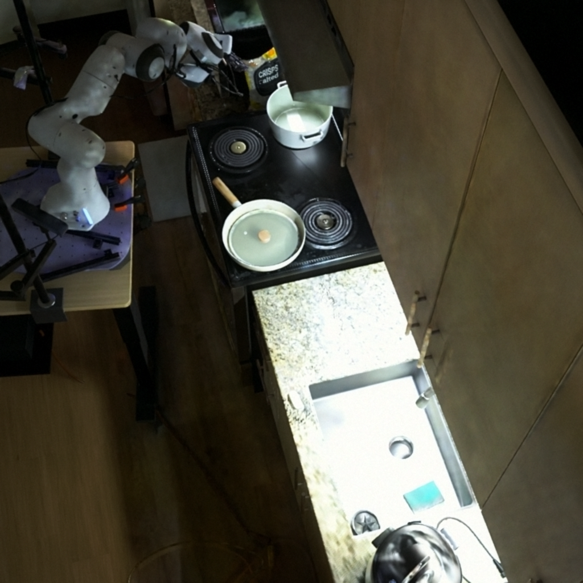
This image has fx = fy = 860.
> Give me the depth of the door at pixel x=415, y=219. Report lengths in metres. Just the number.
1.98
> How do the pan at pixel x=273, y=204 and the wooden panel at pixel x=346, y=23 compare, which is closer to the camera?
wooden panel
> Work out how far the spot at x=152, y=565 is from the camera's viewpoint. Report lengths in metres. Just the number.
3.33
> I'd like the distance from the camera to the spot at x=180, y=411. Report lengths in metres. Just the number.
3.66
